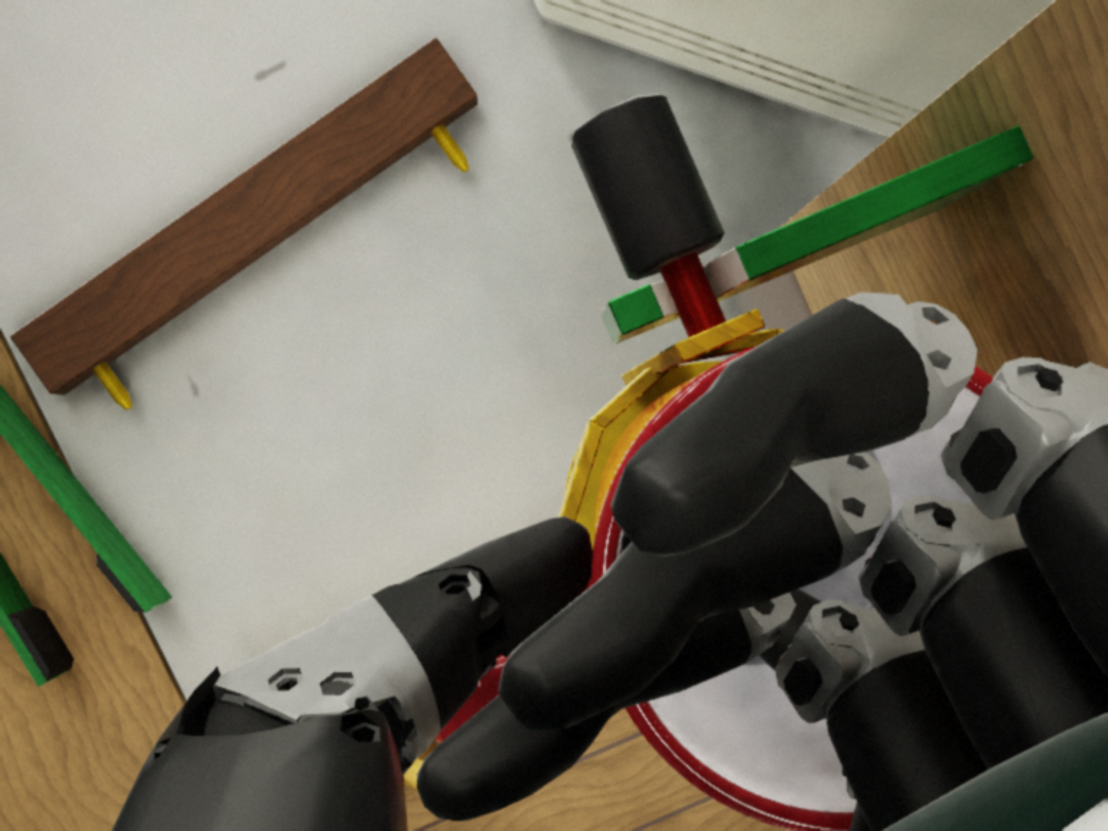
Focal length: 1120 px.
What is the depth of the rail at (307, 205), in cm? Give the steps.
True span ≈ 19.9 cm
Opposite edges: (46, 388), (473, 89)
Apparent span = sqrt((473 - 46)^2 + (388 - 89)^2) = 521 px
Distance from the camera = focal length * true span / apparent span = 1120 * 19.9 / 521 = 42.8 cm
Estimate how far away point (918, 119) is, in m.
0.216
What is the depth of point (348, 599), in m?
0.439
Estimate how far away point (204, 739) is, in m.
0.124
